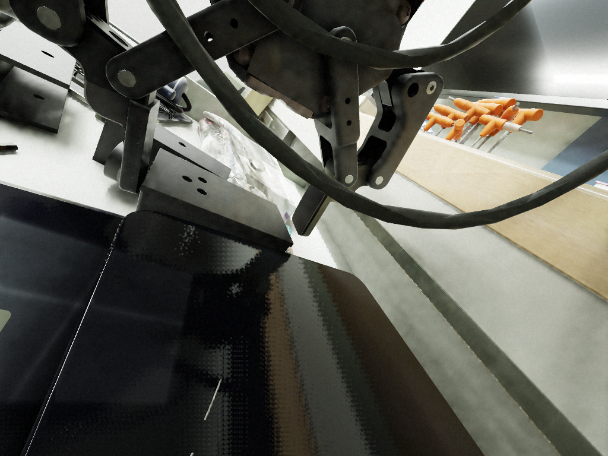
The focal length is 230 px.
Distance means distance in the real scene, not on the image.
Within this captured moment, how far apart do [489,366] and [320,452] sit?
0.586 m

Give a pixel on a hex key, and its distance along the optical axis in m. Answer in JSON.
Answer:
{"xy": [434, 120], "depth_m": 0.442}

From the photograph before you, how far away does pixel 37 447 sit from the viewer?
0.033m

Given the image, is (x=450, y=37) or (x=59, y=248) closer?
(x=59, y=248)

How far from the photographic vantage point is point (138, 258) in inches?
2.64

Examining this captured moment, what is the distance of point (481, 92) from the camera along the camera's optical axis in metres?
0.882

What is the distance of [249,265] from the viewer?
98 millimetres

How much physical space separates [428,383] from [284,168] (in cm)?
39.4

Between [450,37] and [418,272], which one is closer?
[418,272]

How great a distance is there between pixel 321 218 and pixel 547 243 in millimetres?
296

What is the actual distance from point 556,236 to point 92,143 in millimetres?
264

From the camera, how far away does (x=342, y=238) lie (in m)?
0.315

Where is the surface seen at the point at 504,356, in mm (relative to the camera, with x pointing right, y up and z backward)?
(393, -252, -444)

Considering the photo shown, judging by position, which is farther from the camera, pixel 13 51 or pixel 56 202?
pixel 13 51

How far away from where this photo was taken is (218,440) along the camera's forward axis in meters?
0.046

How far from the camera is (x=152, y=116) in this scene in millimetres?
91

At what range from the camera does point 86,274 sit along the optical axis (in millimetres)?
61

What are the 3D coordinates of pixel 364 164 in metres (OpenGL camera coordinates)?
(0.035, 0.036, -0.128)
